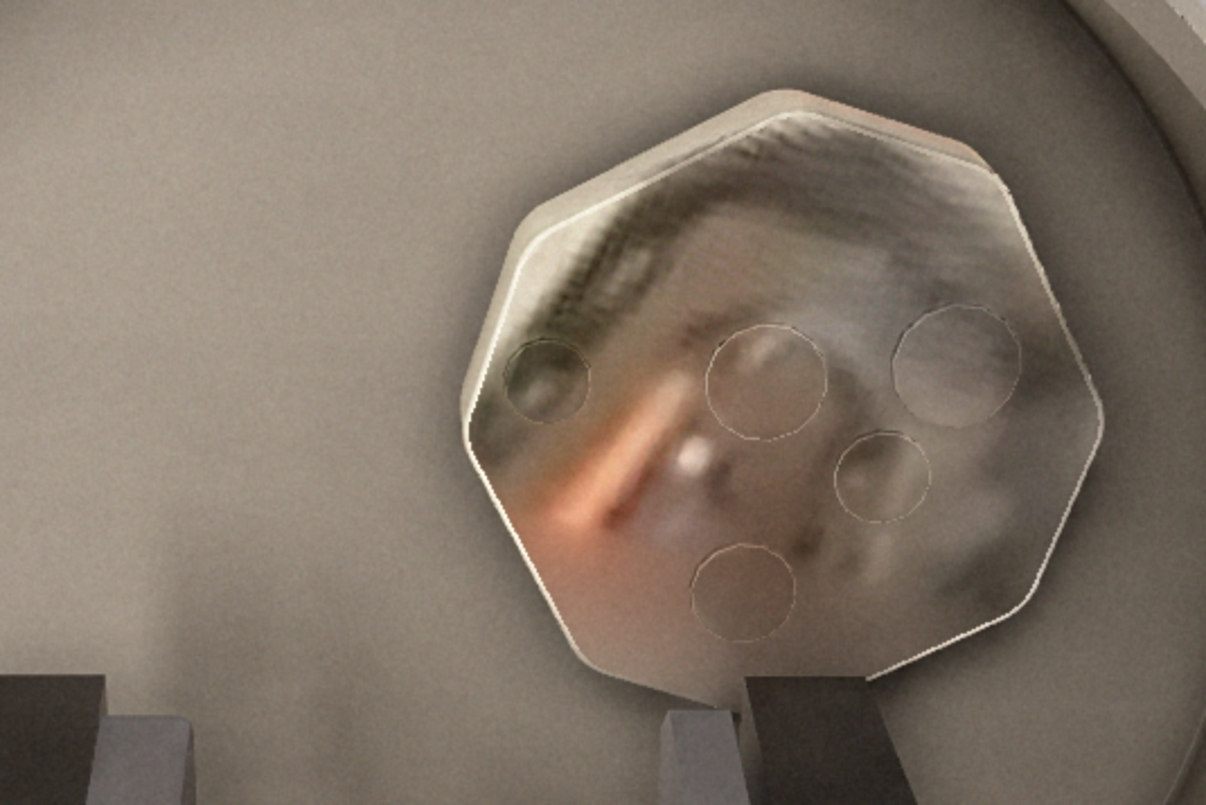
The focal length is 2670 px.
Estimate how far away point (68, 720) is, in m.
0.087
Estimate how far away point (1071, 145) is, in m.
0.103
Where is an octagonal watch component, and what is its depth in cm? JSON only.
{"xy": [882, 337], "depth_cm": 10.0}
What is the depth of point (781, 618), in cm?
10.4
